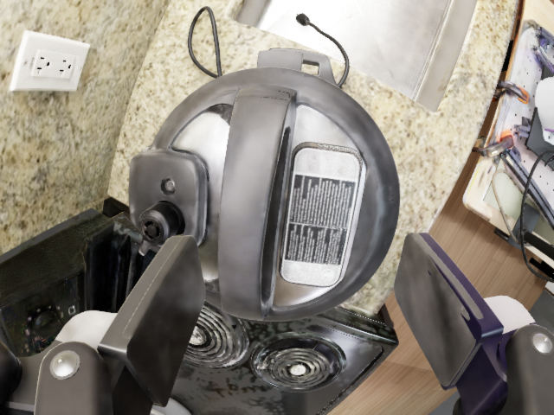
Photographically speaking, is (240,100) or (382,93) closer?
(240,100)

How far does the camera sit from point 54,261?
28.1cm

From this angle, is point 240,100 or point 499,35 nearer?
point 240,100

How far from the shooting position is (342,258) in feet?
0.662

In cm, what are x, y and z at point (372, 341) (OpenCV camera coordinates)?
(18.3, 25.6, 45.0)

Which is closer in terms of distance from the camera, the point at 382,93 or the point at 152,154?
the point at 152,154

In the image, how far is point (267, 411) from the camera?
1.837 feet

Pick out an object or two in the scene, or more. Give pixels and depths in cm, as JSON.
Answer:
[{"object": "black power cord", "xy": [191, 29], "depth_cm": 37.2}]

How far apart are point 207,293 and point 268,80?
18.4 cm

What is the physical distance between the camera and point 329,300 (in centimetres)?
21.2

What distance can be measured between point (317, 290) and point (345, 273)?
0.028m

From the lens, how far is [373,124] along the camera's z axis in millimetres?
182

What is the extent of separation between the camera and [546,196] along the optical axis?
453mm

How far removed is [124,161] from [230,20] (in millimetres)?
325

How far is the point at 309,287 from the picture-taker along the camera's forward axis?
0.697ft

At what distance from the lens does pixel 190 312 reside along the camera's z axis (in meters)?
0.060

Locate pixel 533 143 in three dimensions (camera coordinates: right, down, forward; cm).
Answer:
(58.3, -14.5, 40.3)

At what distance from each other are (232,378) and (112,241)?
396mm
